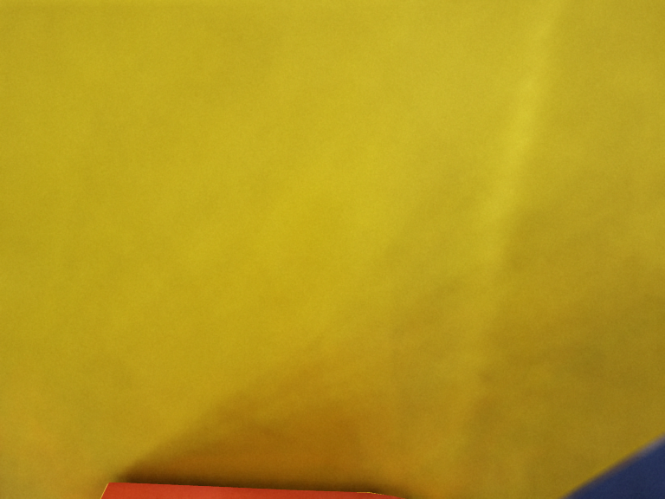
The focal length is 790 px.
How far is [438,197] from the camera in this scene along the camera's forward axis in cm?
8.3

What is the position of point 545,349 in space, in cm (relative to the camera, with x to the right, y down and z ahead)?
(2.4, 1.1, 9.0)

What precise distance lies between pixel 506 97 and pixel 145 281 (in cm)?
4.3

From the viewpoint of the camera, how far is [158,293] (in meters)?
0.087

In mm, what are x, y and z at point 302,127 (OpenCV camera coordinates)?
(-3, -12, 79)

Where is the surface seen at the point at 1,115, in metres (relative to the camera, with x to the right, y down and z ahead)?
(-0.033, -0.013, 0.079)

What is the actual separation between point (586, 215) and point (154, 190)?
46 millimetres

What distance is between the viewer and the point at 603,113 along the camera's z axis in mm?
79

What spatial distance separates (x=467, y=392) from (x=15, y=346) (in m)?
0.052

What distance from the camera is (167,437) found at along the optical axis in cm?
9.4

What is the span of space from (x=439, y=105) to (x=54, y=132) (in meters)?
0.039

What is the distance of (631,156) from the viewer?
0.266 feet

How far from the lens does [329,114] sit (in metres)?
0.079

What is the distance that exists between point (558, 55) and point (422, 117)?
0.014 m

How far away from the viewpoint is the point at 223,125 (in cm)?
7.9

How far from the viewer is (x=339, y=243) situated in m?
0.085

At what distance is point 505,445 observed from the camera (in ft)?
0.312
